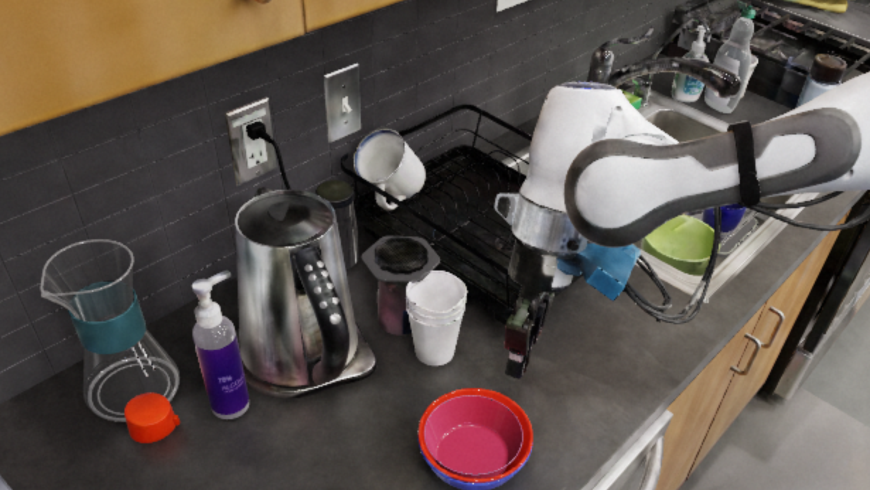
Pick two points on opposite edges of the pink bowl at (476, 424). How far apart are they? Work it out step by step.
True span ≈ 12.0 cm
Opposite edges: (424, 436), (523, 436)
Span in the image = 523 - 424 = 99 px
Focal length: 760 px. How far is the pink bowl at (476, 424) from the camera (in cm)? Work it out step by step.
Depth = focal length * true span / span in the image = 760 * 12.0 / 99 = 92.1 cm
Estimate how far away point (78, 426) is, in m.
0.93
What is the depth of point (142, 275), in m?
1.01
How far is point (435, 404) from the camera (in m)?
0.95
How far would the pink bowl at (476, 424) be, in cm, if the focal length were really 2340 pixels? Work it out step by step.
Depth = focal length * true span / span in the image = 2340 * 12.0 / 99 = 283.6 cm
